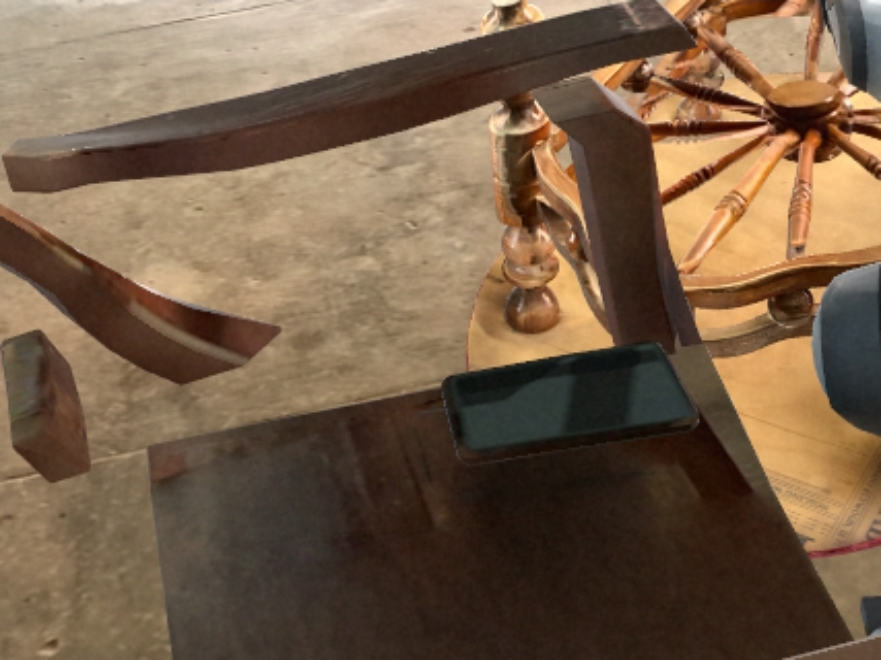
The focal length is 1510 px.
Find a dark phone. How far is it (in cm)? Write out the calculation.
Location: (622, 407)
Opposite edges: (450, 421), (682, 384)
Size in pixels = √((682 − 450)² + (421 − 384)²) = 235 px
Real size ≈ 17.0 cm
Distance from the camera = focal length × real size / size in pixels = 1510 × 17.0 / 235 = 109.2 cm
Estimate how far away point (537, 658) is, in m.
0.94
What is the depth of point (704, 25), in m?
1.87
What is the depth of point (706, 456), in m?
1.08
